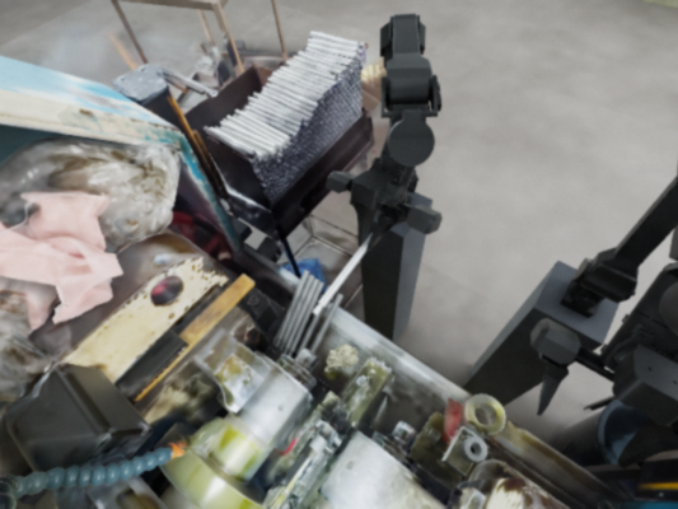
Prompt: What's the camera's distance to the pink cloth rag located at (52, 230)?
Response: Around 16.6 inches.

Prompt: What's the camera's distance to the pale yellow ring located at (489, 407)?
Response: Around 24.0 inches.

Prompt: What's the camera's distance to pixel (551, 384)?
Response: Around 16.1 inches.

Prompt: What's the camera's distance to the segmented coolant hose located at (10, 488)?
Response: Around 8.6 inches.

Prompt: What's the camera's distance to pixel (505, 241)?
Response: Around 72.8 inches.

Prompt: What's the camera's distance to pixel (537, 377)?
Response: Around 39.0 inches.

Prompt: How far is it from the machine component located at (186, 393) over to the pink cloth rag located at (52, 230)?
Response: Around 10.7 inches.

